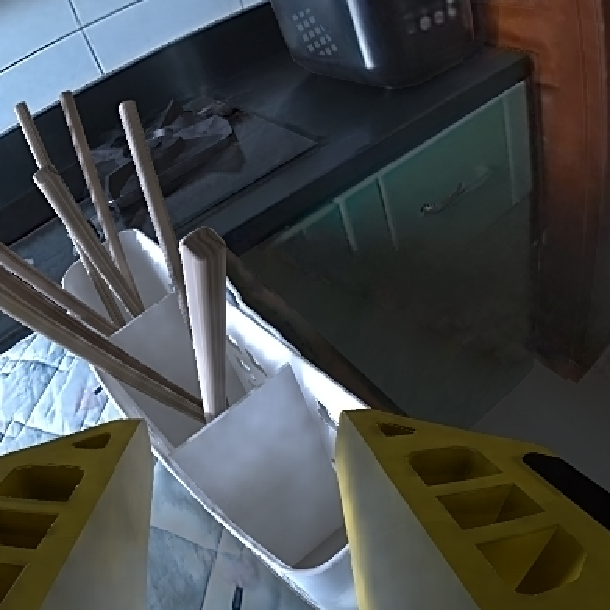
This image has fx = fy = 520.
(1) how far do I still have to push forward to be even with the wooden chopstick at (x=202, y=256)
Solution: 15 mm
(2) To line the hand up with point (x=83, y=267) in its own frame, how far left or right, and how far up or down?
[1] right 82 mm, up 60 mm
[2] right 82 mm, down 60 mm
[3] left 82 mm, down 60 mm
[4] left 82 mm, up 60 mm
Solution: 3
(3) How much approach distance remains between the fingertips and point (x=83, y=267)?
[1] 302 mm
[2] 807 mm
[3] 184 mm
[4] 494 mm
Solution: 3
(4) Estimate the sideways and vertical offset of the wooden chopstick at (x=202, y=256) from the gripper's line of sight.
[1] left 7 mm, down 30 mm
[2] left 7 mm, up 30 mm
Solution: 2
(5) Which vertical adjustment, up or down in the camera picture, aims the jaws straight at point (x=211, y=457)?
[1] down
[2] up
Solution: 1
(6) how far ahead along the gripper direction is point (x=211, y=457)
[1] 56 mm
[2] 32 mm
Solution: 1
